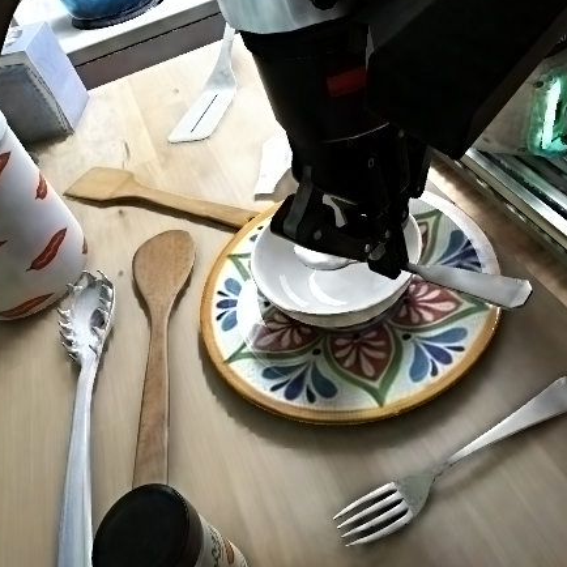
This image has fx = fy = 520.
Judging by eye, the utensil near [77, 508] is 38.8 centimeters from the camera.
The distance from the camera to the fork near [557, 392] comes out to 36.8 centimeters.
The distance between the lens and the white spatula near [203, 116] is 72.9 centimeters.
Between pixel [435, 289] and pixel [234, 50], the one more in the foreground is pixel [435, 289].
